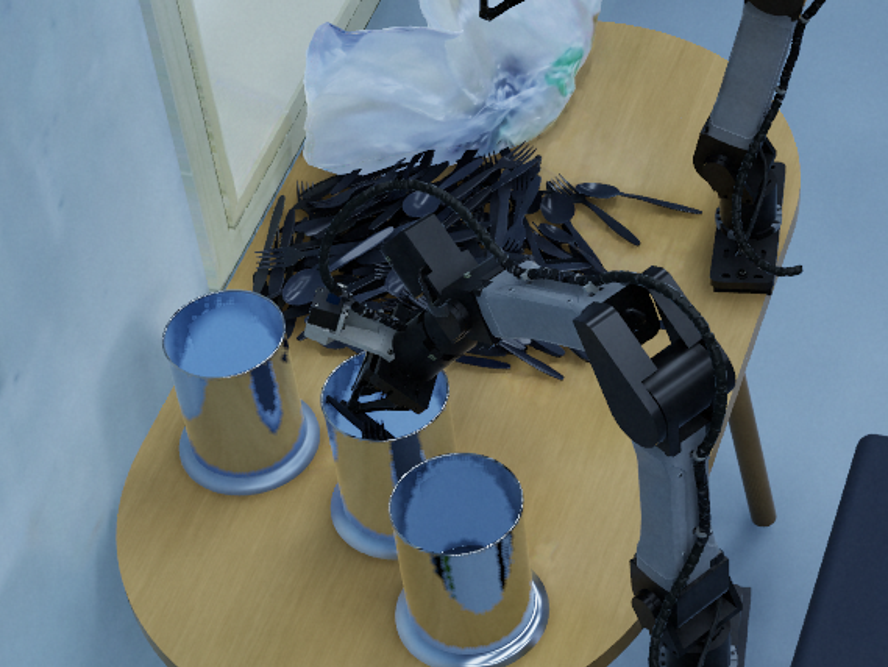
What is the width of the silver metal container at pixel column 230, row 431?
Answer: 0.13 meters
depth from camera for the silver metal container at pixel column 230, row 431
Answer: 2.50 meters
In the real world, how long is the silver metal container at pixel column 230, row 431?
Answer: 0.22 meters
